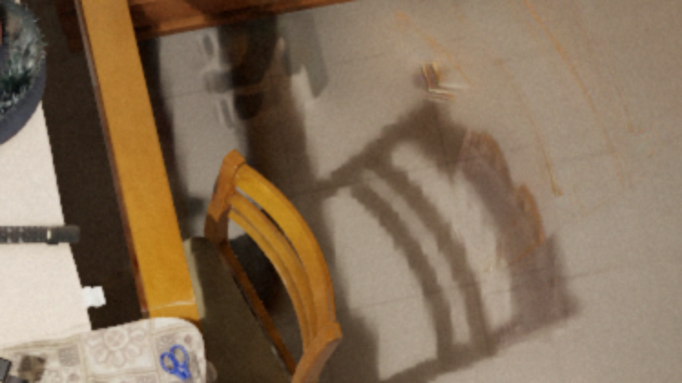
The z-distance from the camera to the cream table runner near <20, 307> is 4.37 meters.
The point at <332, 30> and the cream table runner near <20, 307> are 1.29 meters apart.
A string stretched from the black remote control near <0, 238> to the chair near <241, 382> would measure 0.61 meters.
Of the point at <332, 30> and the blue handled scissors near <183, 372>, the camera is closer to the blue handled scissors near <183, 372>.
Relative to the camera, the chair near <241, 382> sits at a depth of 4.65 meters.
Relative to the camera, the black remote control near <0, 238> sits at a depth of 4.39 meters.
Measured point to point, the point at <51, 267> and the blue handled scissors near <183, 372> are 0.34 meters apart.
